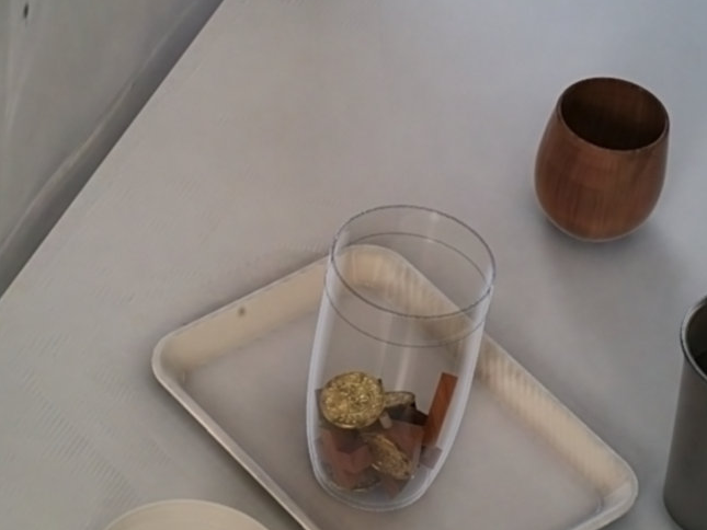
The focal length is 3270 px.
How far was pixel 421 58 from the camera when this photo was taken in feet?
6.644

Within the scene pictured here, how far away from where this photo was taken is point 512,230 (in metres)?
1.923

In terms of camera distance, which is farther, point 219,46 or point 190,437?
point 219,46

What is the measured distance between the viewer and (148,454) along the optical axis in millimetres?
1760

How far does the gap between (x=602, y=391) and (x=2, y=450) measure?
1.116ft

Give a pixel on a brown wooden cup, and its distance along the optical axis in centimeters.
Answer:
(585, 165), 187.2 centimeters

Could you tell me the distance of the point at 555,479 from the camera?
1.781 meters

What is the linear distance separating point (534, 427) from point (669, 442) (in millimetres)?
77

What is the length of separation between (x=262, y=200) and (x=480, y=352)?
17.4 centimetres

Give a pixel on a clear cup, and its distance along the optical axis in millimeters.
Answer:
[411, 350], 1651 millimeters

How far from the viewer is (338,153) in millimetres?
1952

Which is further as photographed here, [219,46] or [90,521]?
[219,46]

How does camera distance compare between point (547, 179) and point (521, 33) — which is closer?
point (547, 179)

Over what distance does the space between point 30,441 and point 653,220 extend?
417 mm

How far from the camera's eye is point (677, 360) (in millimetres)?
1863

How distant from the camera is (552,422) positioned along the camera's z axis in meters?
1.798

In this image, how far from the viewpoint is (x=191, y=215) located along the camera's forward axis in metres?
1.899

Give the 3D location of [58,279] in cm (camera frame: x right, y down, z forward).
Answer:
(-16.7, 0.8, 184.7)

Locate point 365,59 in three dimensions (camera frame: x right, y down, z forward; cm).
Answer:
(0.7, -12.7, 201.8)
